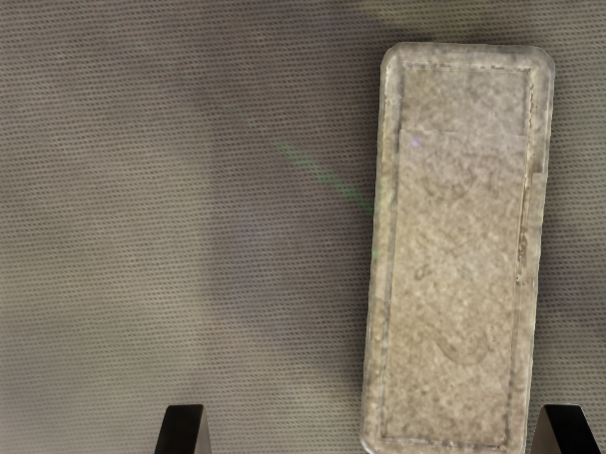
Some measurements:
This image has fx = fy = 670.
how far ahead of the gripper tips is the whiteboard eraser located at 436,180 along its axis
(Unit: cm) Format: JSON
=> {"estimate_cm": 8.3}
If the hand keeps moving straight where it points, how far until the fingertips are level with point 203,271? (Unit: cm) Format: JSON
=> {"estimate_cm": 9.9}
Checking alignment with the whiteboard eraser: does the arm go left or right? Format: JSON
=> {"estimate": "right"}
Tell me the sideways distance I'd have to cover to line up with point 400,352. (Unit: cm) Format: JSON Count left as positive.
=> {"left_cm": -1.5}
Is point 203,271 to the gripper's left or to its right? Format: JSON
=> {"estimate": "left"}
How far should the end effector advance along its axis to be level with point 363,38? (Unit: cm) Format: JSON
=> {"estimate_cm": 13.4}
